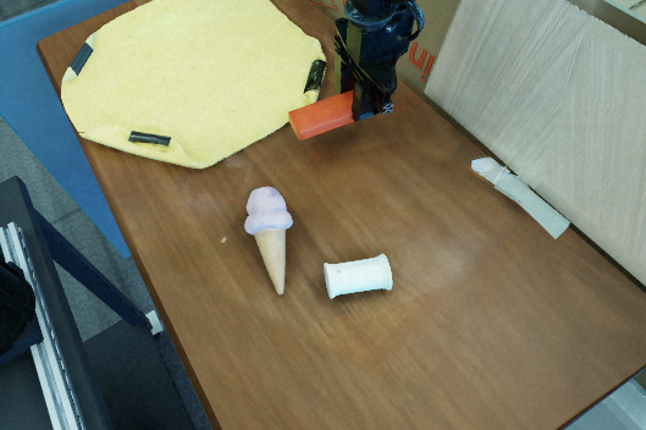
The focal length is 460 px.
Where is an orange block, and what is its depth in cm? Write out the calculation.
Position in the image: (321, 114)
Opposite edges: (319, 101), (329, 130)
Size in the image = sqrt((329 - 319)^2 + (130 - 101)^2) = 31 px
Actual size: about 3.0 cm
Distance from the camera = focal length * actual size / size in the image = 460 * 3.0 / 31 = 44.5 cm
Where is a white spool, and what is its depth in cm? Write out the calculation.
Position in the image: (353, 280)
Opposite edges: (326, 281), (390, 270)
Size in the image = sqrt((390 - 326)^2 + (281 - 270)^2) = 65 px
Actual size: about 5.1 cm
Distance from the camera = focal length * actual size / size in the image = 460 * 5.1 / 65 = 36.1 cm
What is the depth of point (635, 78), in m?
0.303
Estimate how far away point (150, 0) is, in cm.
63.1
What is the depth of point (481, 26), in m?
0.388
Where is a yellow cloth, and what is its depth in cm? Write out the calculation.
Position in the image: (159, 92)
Opposite edges: (81, 136), (292, 22)
Size in the image = sqrt((292 - 81)^2 + (136 - 22)^2) = 240 px
Actual size: about 28.8 cm
Distance from the camera = focal length * actual size / size in the image = 460 * 28.8 / 240 = 55.2 cm
